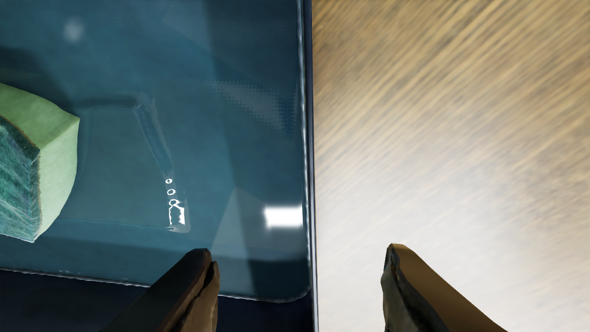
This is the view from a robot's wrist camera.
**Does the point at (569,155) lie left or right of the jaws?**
right

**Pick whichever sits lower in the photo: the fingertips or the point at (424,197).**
the fingertips

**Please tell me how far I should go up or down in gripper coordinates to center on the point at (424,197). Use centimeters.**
down 2.9 centimeters

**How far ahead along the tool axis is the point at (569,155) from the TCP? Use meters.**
roughly 0.059 meters

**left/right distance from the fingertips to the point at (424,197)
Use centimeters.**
right 4.5 centimeters

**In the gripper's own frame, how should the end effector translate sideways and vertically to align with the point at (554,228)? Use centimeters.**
right 9.1 centimeters / down 3.8 centimeters

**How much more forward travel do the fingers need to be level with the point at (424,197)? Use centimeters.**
roughly 6.9 centimeters

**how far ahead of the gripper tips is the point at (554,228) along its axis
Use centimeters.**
roughly 6.4 centimeters

